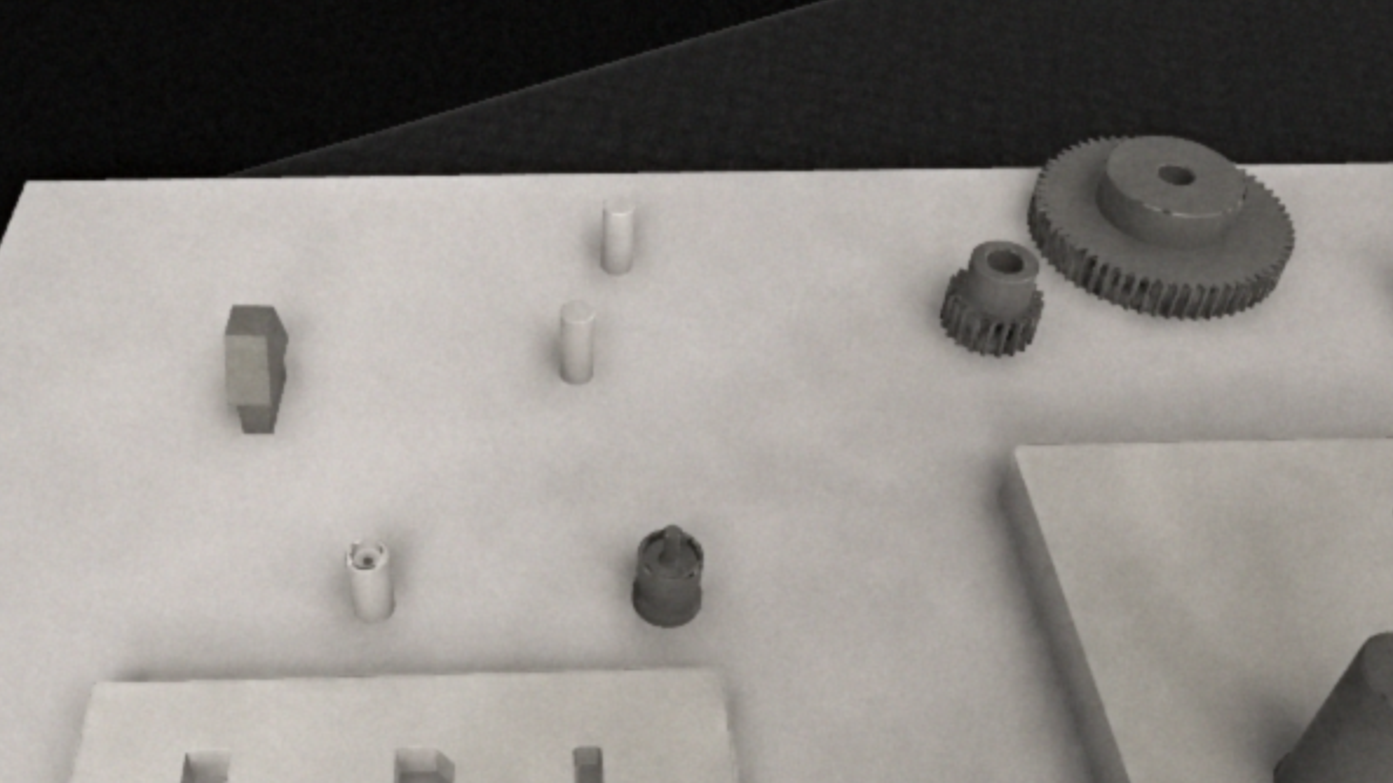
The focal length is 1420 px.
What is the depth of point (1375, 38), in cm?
44.7
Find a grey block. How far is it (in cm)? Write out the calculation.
Location: (263, 348)
Opposite edges: (255, 304), (255, 433)
Apparent size = 433 − 304 = 129 px
Real size ≈ 2.9 cm
Depth = focal length × real size ÷ apparent size = 1420 × 2.9 ÷ 129 = 31.9 cm
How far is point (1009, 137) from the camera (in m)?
0.406
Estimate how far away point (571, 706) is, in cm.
25.2
